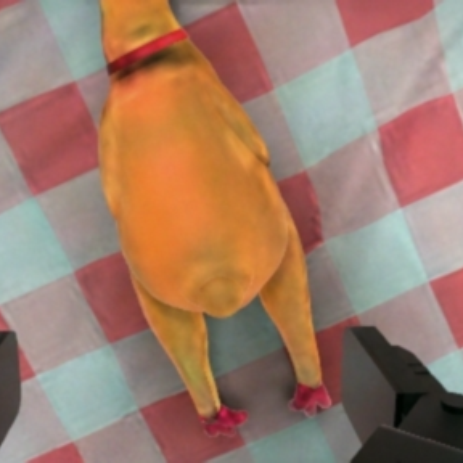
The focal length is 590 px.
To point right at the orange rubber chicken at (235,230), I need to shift 0.020 metres to the right and 0.017 metres up.
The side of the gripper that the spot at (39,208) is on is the left.
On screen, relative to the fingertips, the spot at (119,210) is higher.
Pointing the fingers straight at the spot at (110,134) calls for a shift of 0.028 metres to the left and 0.052 metres up.
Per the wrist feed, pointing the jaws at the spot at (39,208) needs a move up.
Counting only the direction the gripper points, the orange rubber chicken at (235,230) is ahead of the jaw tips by 0.073 metres.
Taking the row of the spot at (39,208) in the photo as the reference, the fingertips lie below it.
